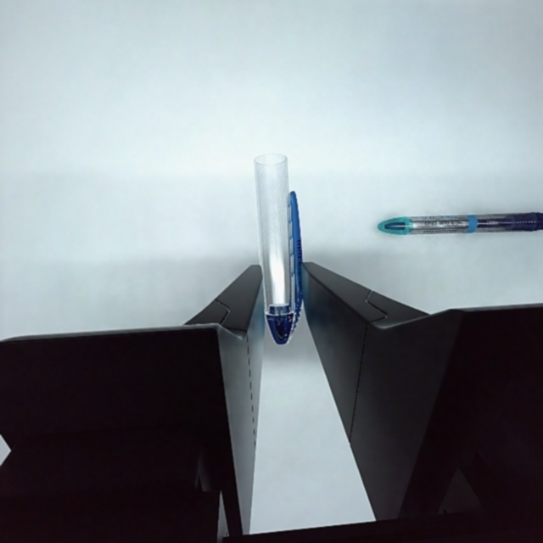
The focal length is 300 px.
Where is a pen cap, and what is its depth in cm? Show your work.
Location: (280, 263)
Edges: (273, 153), (287, 343)
Apparent size = sqrt((287 - 273)^2 + (343 - 153)^2) = 191 px
Real size ≈ 6.4 cm
Depth = focal length * real size / apparent size = 300 * 6.4 / 191 = 10.1 cm
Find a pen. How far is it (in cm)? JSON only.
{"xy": [526, 220], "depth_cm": 16.0}
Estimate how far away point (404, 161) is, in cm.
16.5
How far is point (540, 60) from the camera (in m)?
0.164
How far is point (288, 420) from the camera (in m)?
0.173
